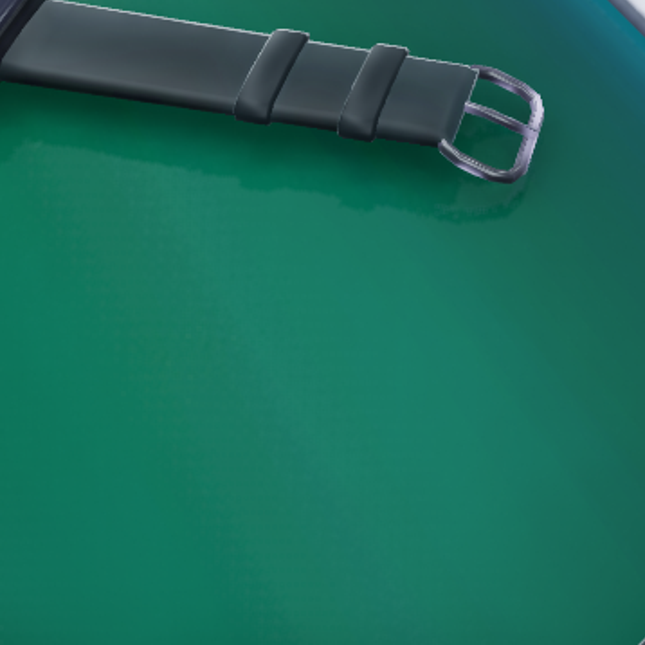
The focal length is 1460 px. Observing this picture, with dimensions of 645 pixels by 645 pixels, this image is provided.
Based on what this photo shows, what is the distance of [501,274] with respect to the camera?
0.718ft

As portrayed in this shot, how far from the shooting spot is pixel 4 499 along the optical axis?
0.19 meters

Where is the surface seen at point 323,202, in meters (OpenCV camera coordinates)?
(0.000, -0.019, 0.231)

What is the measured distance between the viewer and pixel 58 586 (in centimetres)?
18.1

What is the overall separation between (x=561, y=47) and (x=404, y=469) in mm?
100

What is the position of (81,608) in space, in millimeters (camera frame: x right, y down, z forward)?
(-30, 35, 179)

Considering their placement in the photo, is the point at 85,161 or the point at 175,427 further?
the point at 85,161

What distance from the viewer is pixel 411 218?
22.8 cm

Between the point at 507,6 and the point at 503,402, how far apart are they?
9.6cm

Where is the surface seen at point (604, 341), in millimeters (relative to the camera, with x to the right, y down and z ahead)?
(41, 3, 209)

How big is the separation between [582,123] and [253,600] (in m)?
0.11

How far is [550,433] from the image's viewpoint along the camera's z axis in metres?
0.20

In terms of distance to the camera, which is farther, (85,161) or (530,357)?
(85,161)

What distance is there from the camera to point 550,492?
0.621 feet

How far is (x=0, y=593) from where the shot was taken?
0.18 m

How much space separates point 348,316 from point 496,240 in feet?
0.09

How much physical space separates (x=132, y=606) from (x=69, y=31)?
11.1cm

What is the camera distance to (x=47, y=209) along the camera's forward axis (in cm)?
23.1

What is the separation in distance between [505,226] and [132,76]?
0.215 feet

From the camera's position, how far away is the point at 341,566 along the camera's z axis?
0.18 m
